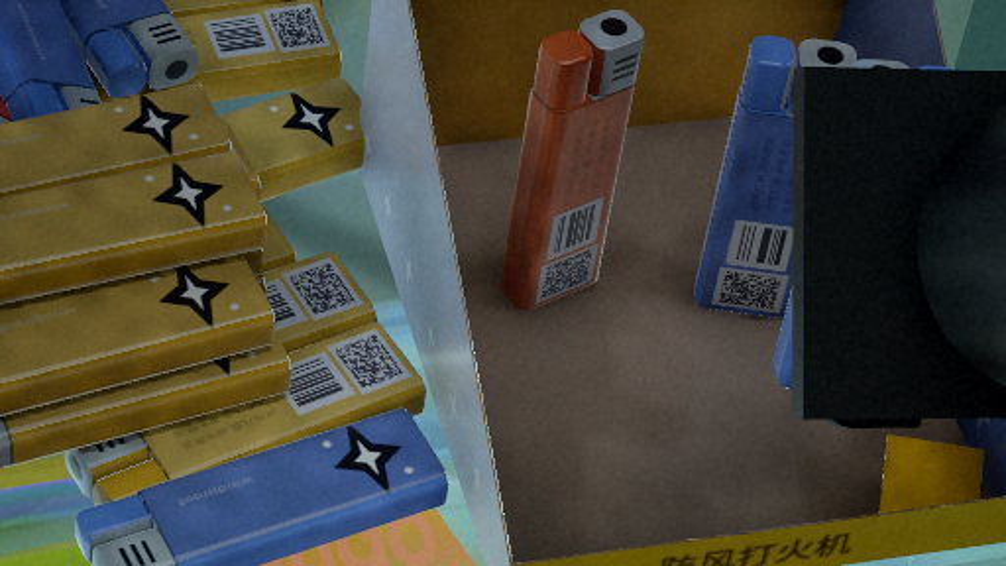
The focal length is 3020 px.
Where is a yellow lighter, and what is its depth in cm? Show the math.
Location: (140, 403)
Endpoints: (135, 381), (149, 428)
Span in the image = √((149 - 135)² + (428 - 381)²) = 49 px
True span ≈ 1.1 cm
Distance = focal length · true span / span in the image = 3020 · 1.1 / 49 = 67.8 cm
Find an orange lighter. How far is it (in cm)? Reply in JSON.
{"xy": [590, 144], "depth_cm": 70.7}
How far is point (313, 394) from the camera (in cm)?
70.1
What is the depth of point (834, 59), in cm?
69.3
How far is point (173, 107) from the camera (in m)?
0.726
